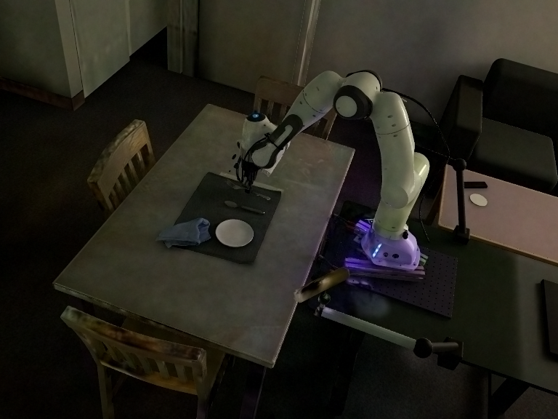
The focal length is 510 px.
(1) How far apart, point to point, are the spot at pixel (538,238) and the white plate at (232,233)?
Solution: I'd say 5.5 feet.
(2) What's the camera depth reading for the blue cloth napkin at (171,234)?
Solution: Roughly 6.1 feet.
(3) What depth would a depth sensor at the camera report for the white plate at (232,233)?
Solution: Estimated at 6.3 feet.
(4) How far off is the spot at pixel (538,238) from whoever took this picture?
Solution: The depth is 8.6 feet.
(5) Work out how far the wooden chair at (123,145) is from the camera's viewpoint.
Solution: Roughly 6.8 feet from the viewpoint.
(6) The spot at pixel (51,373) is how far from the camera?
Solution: Somewhere near 7.4 feet.
